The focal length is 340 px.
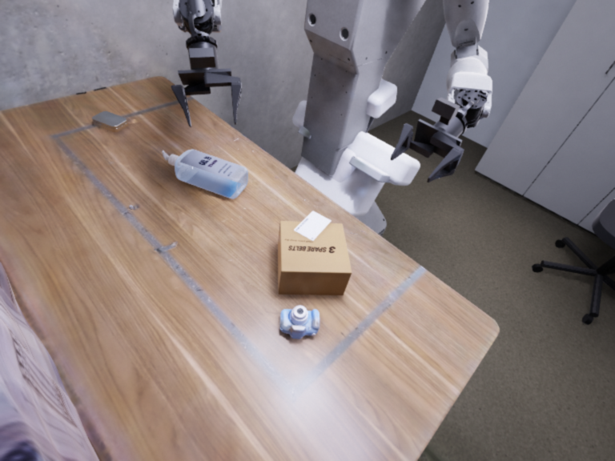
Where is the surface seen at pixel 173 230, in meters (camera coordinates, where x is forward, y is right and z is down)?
(0.859, -0.335, 0.001)

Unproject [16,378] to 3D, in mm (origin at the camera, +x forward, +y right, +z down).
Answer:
(288, -243, 124)

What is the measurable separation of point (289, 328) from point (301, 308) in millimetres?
46

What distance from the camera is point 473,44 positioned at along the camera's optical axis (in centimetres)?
103.9

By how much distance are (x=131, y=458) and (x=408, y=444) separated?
0.457 metres

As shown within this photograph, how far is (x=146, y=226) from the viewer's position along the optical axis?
0.858m

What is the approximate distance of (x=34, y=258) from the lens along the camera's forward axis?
755 mm

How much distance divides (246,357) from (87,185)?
652mm

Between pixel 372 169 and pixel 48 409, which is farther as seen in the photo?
pixel 372 169

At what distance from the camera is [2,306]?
1.590 feet

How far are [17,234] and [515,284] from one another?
2.304 meters

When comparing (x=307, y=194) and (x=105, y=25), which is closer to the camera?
(x=307, y=194)

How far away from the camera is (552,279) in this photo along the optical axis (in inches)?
83.43

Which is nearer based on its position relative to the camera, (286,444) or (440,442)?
(286,444)

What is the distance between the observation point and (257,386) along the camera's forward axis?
0.635m

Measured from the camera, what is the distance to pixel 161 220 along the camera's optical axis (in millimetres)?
877

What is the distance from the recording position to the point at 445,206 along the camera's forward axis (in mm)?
2466

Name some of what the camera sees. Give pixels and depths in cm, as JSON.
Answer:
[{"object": "small gray box", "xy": [109, 124], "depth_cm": 108.9}, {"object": "white card", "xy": [307, 227], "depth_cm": 80.6}, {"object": "soap dispenser", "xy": [220, 178], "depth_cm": 91.7}, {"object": "cardboard box", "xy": [301, 266], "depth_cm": 72.6}]
